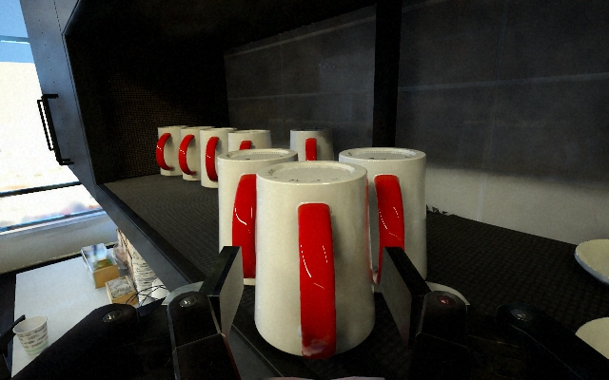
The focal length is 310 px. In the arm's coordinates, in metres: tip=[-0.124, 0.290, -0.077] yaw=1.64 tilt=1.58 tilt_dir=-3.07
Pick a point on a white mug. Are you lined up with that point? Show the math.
White mug: at (295, 204)
Spot straight below the gripper: (312, 271)
Gap right in the picture ≈ -0.009 m
Gap up in the picture ≈ 0.036 m
Picture right, in the arm's axes = (cos(yaw), sin(yaw)) = (cos(1.64), sin(1.64)) = (-0.069, 0.998)
Picture up, in the arm's axes = (-sin(yaw), cos(yaw)) = (-0.998, -0.069)
Move = gap right · picture right + gap up · picture up = -0.009 · (-0.069, 0.998) + 0.036 · (-0.998, -0.069) = (-0.035, -0.011) m
Goal = tip + move = (-0.124, 0.290) + (-0.035, -0.011) = (-0.159, 0.279) m
Length of the move = √((-0.035)² + (-0.011)²) = 0.037 m
Lined up (within 0.02 m)? 0.037 ≥ 0.02, so no
